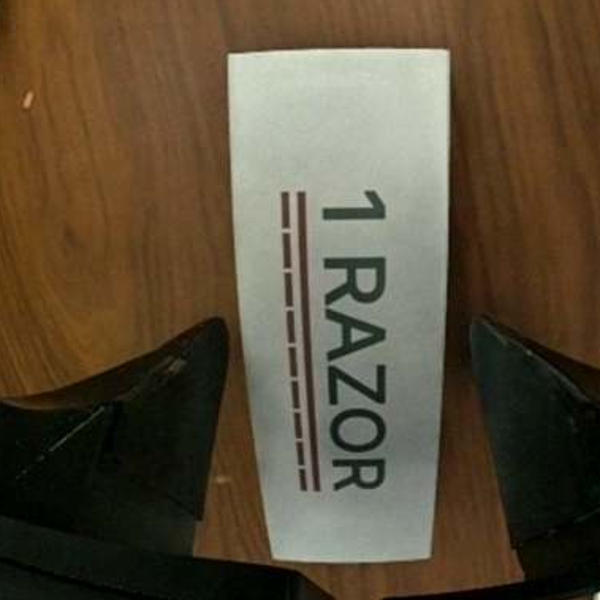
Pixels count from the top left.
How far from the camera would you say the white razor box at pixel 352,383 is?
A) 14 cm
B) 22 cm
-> A)
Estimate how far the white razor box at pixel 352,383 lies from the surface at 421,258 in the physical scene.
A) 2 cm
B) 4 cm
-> B)
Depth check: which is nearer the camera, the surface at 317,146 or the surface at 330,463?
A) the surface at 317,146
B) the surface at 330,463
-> A)
